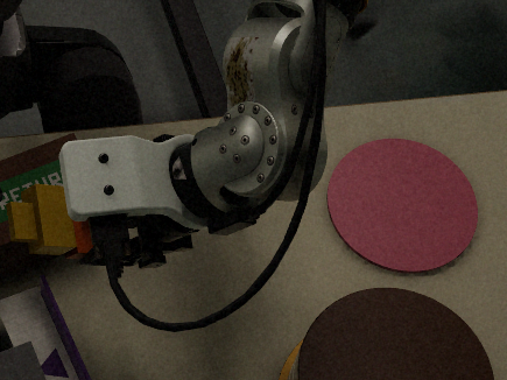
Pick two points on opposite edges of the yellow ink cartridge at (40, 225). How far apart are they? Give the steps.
Real size ~ 4.7 cm
Edges: (35, 184), (45, 253)
Size in the image = sqrt((45 - 35)**2 + (253 - 184)**2) = 70 px
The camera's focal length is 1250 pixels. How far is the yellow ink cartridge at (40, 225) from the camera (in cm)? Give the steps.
Depth = focal length * real size / size in the image = 1250 * 4.7 / 70 = 83.9 cm
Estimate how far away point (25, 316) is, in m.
0.860
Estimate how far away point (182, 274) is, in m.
0.976
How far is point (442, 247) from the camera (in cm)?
100.1
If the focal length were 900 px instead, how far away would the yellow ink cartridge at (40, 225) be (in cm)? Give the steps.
Depth = focal length * real size / size in the image = 900 * 4.7 / 70 = 60.4 cm
